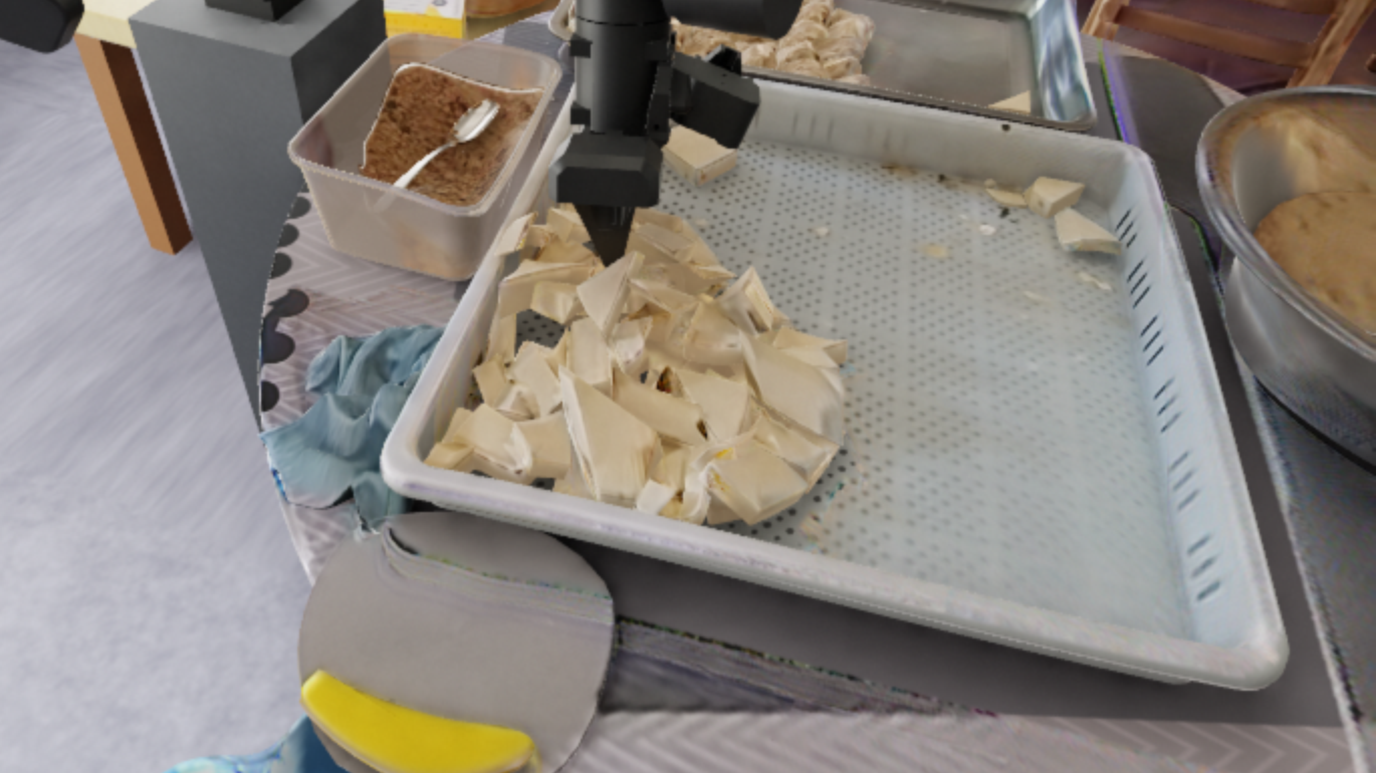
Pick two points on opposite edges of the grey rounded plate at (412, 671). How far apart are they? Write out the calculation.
Physical size ≈ 15.9 cm
Edges: (301, 621), (602, 693)
Size in the image = √((602 − 301)² + (693 − 621)²) = 309 px
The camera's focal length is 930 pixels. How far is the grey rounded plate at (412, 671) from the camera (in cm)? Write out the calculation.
Distance from the camera = focal length × physical size ÷ size in the image = 930 × 15.9 ÷ 309 = 47.9 cm
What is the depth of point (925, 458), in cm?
57.4
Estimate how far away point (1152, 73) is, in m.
0.955
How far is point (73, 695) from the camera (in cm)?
110.4
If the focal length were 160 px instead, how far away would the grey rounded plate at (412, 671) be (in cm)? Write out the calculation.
Distance from the camera = focal length × physical size ÷ size in the image = 160 × 15.9 ÷ 309 = 8.2 cm
